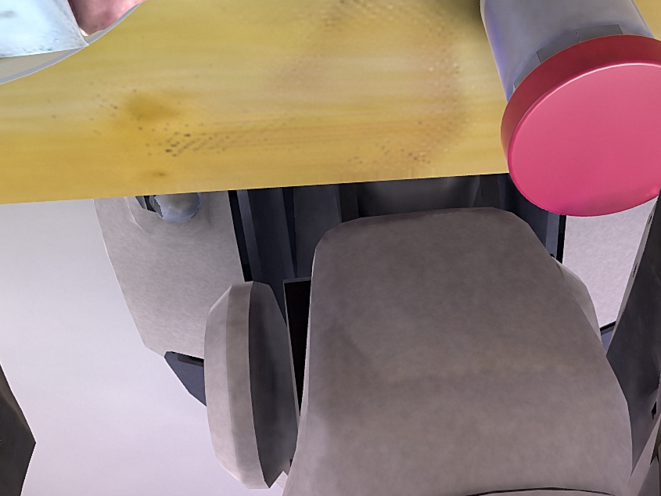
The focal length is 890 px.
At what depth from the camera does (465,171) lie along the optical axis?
42.3 centimetres

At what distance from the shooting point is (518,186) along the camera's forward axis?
0.989 feet

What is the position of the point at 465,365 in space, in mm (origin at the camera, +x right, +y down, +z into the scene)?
(70, 61, 461)

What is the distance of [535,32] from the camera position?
0.993 ft

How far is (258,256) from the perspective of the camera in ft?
2.861

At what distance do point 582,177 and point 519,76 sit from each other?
0.040 meters

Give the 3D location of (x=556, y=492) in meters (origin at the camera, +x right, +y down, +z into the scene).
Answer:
(0.109, 0.118, 0.433)

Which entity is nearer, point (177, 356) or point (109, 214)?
point (109, 214)

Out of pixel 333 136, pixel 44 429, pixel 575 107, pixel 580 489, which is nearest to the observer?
pixel 575 107

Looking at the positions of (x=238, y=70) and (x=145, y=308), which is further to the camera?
(x=145, y=308)

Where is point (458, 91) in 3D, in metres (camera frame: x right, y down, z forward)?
(0.056, -0.068, 0.389)

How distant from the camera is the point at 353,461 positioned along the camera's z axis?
1.467ft

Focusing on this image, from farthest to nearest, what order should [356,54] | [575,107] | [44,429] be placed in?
1. [44,429]
2. [356,54]
3. [575,107]

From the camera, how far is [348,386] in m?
0.465

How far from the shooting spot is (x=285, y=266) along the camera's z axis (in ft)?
3.196

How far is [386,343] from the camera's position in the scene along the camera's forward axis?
47.7 centimetres

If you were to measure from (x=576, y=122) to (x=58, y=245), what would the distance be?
1190 mm

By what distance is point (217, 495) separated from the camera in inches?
76.59

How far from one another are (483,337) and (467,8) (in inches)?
7.31

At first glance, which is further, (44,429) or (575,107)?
(44,429)

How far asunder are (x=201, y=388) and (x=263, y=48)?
743mm

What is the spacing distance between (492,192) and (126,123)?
573 mm

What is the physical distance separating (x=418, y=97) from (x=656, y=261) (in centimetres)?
29.3
